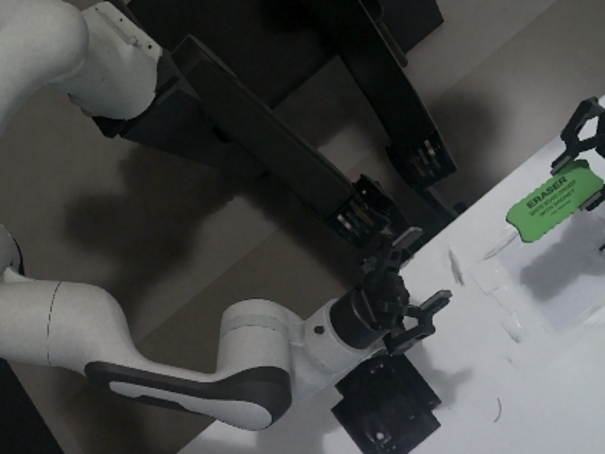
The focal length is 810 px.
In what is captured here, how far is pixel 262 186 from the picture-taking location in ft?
7.05

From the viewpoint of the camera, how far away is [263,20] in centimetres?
168.9

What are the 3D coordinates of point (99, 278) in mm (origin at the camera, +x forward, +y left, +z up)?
(2276, 563, -142)

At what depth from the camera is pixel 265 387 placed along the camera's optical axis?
3.265 feet

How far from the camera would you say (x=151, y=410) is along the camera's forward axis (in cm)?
220.7

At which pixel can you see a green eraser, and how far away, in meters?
(578, 178), 0.998 meters

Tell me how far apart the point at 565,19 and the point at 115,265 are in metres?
1.35

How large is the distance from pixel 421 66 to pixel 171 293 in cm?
89.8

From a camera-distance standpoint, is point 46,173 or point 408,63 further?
point 46,173

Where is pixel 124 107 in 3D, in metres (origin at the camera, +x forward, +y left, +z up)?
(1.432, 0.311, 0.210)

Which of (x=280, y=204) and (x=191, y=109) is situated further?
(x=280, y=204)

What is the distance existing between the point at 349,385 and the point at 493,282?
0.28 metres

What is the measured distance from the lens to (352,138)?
6.836 ft

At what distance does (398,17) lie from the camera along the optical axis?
1.83 m

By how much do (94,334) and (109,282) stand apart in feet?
4.17

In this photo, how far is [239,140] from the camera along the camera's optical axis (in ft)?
5.12

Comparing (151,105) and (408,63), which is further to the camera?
(408,63)

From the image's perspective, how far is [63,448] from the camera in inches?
89.69
